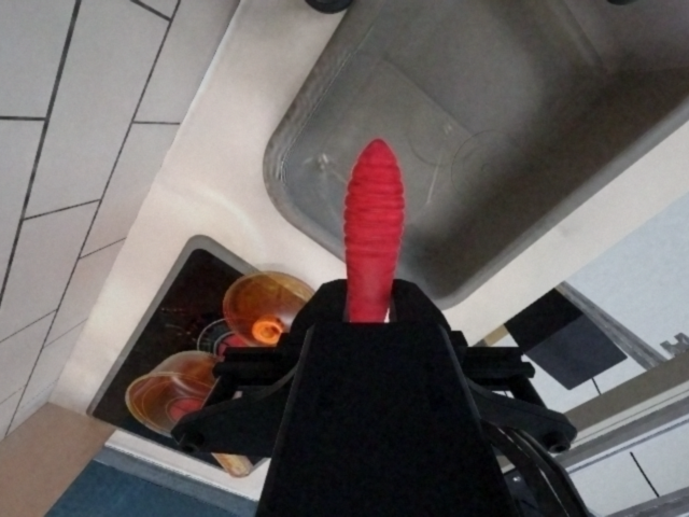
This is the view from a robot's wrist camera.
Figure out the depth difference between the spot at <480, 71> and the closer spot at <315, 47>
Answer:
approx. 4.3 cm
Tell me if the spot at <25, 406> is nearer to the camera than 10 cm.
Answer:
no
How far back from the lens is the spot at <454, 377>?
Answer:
approx. 4.0 cm
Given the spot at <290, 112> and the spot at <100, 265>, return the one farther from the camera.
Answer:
the spot at <100, 265>
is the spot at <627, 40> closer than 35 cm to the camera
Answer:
yes
